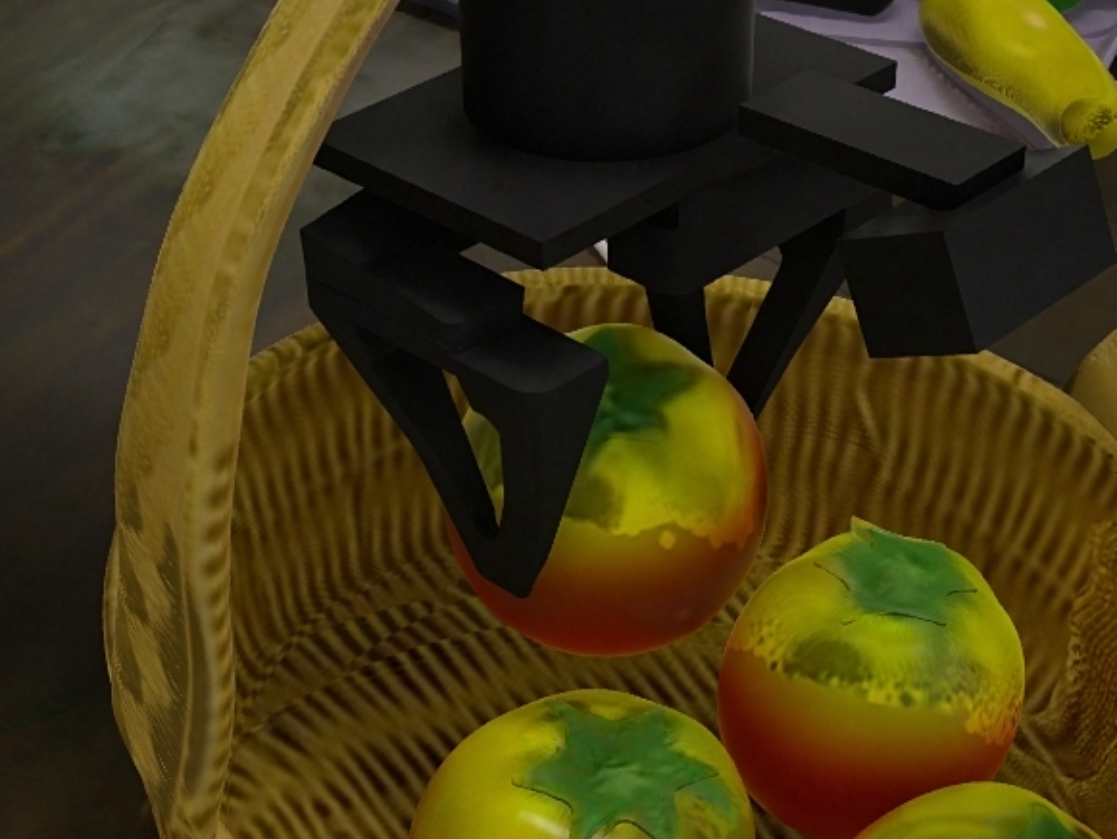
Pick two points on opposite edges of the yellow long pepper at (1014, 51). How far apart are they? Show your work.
True span ~ 3.6 cm
Endpoints: (982, 90), (1053, 5)
Span in pixels = sqrt((1053 - 982)**2 + (90 - 5)**2) = 111 px
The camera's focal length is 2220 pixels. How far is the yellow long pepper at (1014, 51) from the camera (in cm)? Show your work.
Distance from the camera = focal length * true span / span in pixels = 2220 * 3.6 / 111 = 72.0 cm
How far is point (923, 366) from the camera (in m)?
0.546
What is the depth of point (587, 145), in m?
0.415
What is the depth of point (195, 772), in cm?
39.2
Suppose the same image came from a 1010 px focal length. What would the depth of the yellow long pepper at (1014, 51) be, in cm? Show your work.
Distance from the camera = focal length * true span / span in pixels = 1010 * 3.6 / 111 = 32.8 cm
